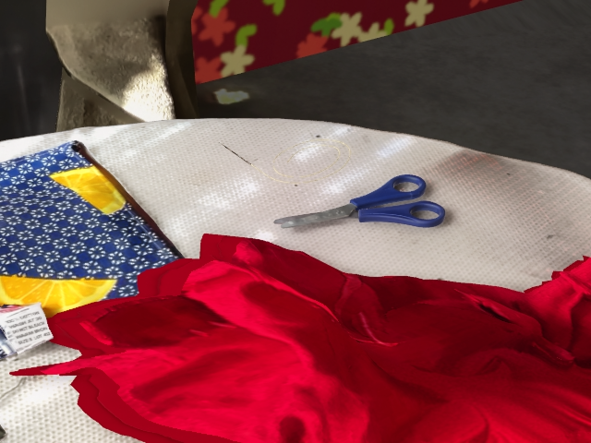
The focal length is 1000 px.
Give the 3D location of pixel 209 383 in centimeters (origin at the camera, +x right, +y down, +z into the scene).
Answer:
(-4.9, 9.2, 56.5)

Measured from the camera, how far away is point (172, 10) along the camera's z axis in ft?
4.035

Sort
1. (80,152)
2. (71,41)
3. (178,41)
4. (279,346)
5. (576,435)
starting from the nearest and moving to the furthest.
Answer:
(576,435) → (279,346) → (80,152) → (71,41) → (178,41)

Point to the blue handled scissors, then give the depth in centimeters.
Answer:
(364, 203), 71.2 centimeters

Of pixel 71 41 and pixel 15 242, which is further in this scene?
pixel 71 41

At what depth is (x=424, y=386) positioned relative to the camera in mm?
568

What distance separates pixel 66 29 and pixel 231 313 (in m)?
0.661

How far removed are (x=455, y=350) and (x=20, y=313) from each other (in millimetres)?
263

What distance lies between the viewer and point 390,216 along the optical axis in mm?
701

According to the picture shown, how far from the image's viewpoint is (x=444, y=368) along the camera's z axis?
58.0cm

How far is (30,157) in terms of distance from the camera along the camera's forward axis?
753 millimetres

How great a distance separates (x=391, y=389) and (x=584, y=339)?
0.128 m

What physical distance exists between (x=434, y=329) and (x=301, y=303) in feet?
0.273

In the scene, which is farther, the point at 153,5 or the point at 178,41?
the point at 178,41

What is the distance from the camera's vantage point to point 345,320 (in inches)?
24.27

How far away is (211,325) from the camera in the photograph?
0.603m

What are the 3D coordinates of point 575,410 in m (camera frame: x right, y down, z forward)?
(0.156, 0.105, 0.553)

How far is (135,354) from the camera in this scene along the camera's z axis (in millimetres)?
583
